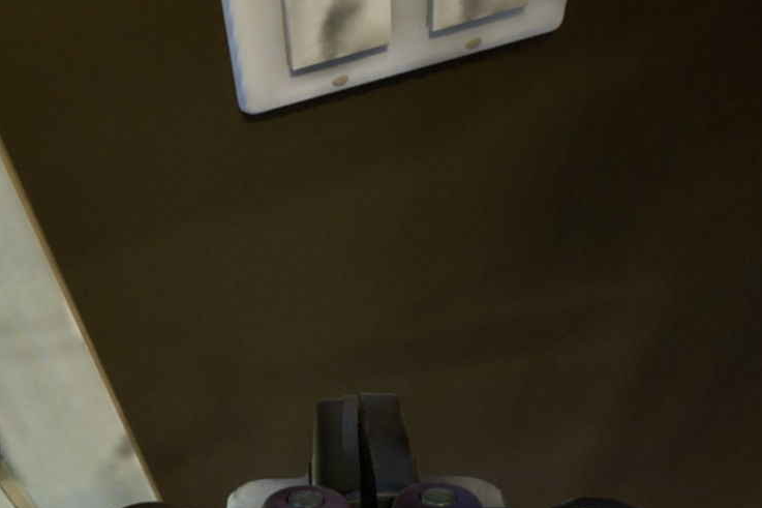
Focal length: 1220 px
Question: Should the end effector go left or right so it's aligned with the spot at <264, 317>?
Answer: Left.

Question: How far to the left or right of where the gripper is pointing is the spot at <639, 6>?
Answer: Right: 4.3 in.

Question: Would you need to slide right to line up with the spot at <543, 338>?
Answer: Yes.

Question: Measured only along the gripper's pointing direction, how far away from the fingertips is the spot at <639, 6>?
Answer: ~9.9 in.

Question: What is the distance between the camera and the spot at <543, 338>?
Answer: ~25.0 in.

